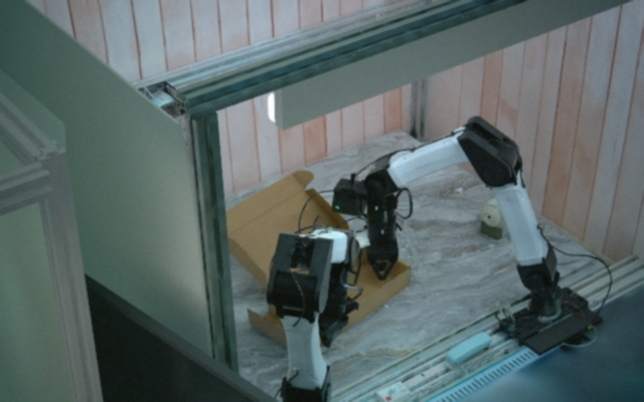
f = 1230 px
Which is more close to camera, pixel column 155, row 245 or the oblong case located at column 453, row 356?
pixel column 155, row 245
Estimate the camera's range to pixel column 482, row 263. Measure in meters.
2.74 meters
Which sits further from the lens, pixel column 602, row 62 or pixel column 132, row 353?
pixel column 602, row 62
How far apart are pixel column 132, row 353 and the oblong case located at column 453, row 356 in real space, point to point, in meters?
1.02 meters
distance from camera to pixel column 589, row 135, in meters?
2.77 meters
